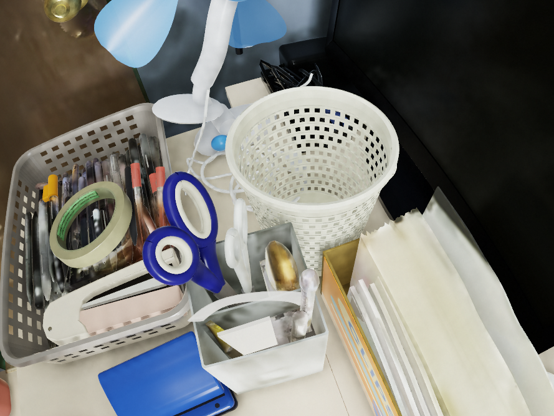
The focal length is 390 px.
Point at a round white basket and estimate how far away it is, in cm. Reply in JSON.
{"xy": [334, 216], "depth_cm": 27.9}
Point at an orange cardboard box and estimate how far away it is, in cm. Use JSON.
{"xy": [339, 305], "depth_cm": 32.8}
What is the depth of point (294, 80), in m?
0.479
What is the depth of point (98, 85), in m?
0.512
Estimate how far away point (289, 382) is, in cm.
36.1
